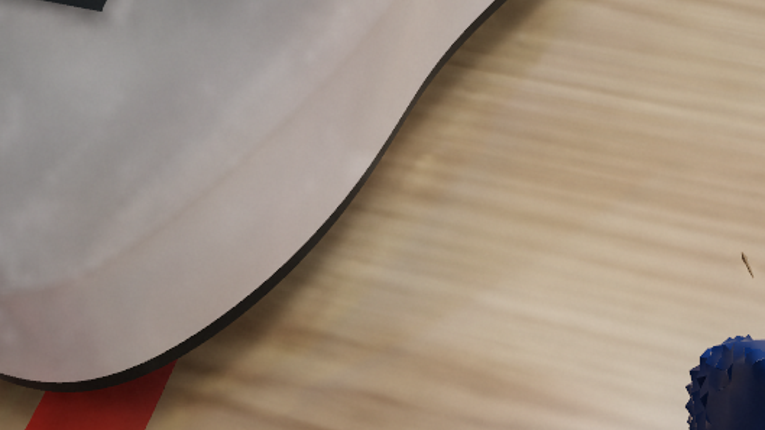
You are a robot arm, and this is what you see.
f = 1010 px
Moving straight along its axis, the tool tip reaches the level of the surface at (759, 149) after 7 centimeters.
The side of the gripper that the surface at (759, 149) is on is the right.
